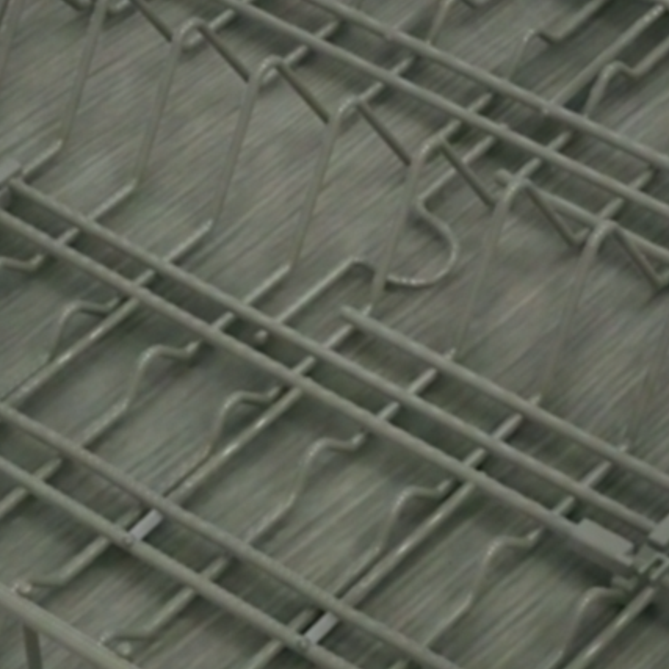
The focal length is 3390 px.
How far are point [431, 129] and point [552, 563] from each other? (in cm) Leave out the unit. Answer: 17.4
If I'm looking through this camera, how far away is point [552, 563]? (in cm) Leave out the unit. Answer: 87.2
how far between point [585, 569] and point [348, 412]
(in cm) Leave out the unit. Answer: 7.7
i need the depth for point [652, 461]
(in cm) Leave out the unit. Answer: 89.7
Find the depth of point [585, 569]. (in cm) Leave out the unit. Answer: 87.0
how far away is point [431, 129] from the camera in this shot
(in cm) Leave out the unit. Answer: 99.7
